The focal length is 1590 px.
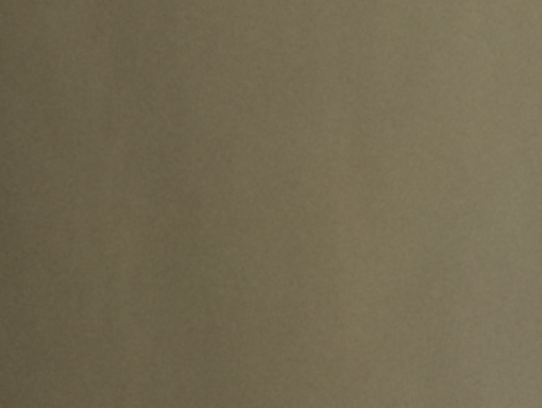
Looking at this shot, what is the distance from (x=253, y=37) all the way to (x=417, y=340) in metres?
0.015

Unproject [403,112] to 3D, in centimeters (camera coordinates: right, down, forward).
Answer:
(0.5, -0.4, 6.5)

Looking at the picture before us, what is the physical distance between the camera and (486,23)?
0.063m

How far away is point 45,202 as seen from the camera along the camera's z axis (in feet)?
0.239

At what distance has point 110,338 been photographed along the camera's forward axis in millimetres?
74

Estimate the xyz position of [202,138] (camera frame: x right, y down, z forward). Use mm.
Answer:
(-3, -3, 67)

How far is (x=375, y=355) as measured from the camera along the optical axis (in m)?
0.070

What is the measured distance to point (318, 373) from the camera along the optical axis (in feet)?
0.232

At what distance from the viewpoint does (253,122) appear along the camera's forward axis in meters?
0.066

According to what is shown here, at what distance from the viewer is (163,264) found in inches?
2.80

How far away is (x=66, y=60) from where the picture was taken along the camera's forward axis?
0.225 feet

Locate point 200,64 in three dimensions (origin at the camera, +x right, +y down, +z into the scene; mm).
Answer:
(-3, -6, 66)

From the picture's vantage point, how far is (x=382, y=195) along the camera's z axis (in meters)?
0.066
